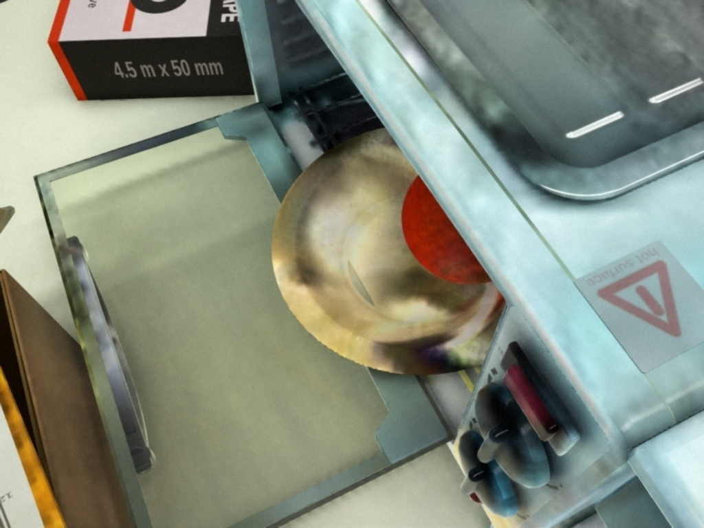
- Depth reading at point (366,218)?
A) 79 centimeters B) 38 centimeters
- B)
- farther from camera: point (445,203) or point (696,370)?
A) point (696,370) B) point (445,203)
- B)
- what is distance of point (148,1) to the camera
A) 21 centimeters B) 48 centimeters C) 14 centimeters D) 32 centimeters
- B)
